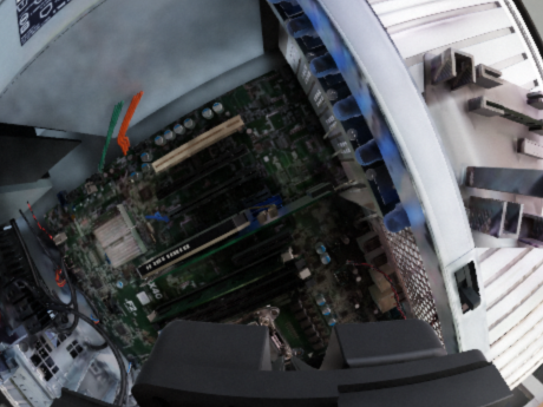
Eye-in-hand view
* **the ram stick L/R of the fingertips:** left
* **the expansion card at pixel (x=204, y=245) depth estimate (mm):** 177
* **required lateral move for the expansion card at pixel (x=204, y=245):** left
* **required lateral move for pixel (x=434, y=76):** right
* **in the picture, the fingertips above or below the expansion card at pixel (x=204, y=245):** below
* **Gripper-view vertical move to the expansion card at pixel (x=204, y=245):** up
